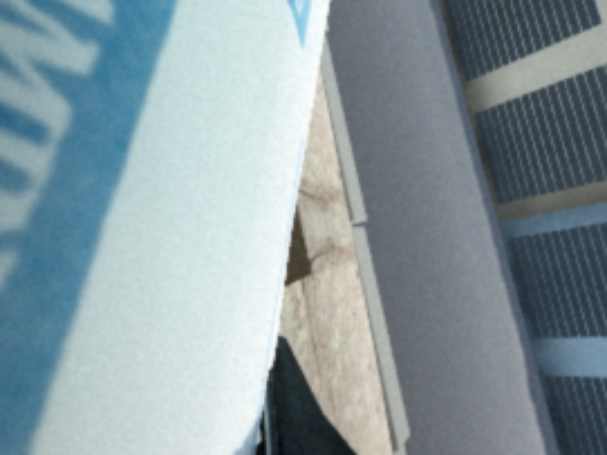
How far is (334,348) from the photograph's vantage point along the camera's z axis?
1.28 meters

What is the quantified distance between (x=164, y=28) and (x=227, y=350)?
3.1 cm

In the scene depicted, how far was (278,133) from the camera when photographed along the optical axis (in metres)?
0.05

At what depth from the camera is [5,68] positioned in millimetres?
19

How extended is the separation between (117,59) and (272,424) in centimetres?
5.5

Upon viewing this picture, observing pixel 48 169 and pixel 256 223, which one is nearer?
pixel 48 169

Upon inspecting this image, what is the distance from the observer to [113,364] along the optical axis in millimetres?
23

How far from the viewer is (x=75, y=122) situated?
0.02 metres

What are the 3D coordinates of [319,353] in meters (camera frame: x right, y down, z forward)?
(0.042, 0.433, 1.189)

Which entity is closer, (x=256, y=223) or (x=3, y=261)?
(x=3, y=261)

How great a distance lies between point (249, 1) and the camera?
0.04 metres

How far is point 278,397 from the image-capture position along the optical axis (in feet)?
0.21

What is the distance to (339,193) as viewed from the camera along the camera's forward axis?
1.56 meters

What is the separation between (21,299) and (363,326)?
1.57m

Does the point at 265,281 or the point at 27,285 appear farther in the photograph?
the point at 265,281

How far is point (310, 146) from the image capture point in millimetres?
1427

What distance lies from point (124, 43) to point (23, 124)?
0.035 ft

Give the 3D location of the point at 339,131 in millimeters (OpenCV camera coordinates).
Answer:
(154, -459, 1676)

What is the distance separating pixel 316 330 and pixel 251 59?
4.019ft

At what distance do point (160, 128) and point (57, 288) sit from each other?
15 mm

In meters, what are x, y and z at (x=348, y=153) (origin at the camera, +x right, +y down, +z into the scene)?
(0.199, -0.357, 1.704)
